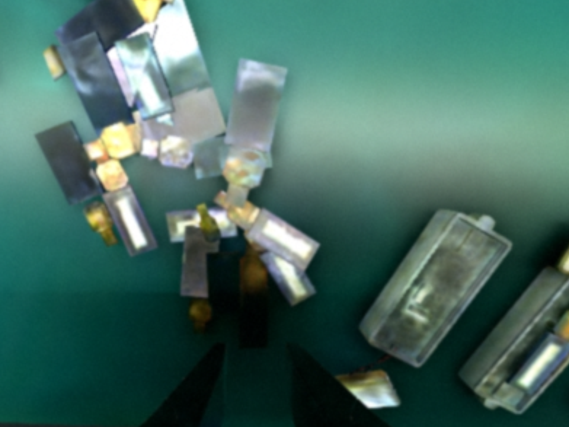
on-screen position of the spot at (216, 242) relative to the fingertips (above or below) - Above
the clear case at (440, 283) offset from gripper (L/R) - Right: 70 mm
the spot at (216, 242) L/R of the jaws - Left
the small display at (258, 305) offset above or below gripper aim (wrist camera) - Up: 13 mm
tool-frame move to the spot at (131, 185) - Left: 46 mm, up: 61 mm, forward: 15 mm
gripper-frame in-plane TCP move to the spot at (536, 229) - Right: 110 mm, up: 44 mm
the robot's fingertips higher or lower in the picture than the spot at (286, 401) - Higher
